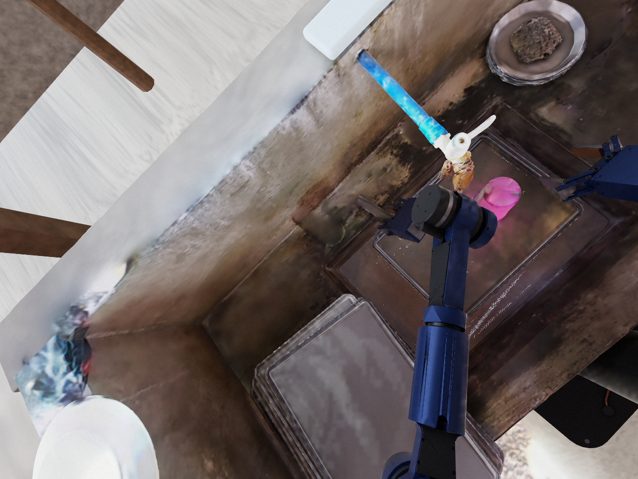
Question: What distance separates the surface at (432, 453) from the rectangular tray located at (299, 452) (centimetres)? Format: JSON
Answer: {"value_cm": 54.8}

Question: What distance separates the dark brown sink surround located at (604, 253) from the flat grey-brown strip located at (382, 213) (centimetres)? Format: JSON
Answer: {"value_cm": 49.7}

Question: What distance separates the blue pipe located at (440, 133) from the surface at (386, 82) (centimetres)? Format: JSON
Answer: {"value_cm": 12.4}

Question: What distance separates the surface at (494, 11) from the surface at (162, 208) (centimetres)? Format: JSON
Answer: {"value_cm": 87.3}

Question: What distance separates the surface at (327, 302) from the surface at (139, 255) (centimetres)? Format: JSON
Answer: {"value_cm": 47.2}

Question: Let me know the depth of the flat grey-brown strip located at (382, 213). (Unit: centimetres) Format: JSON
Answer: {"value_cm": 80.2}

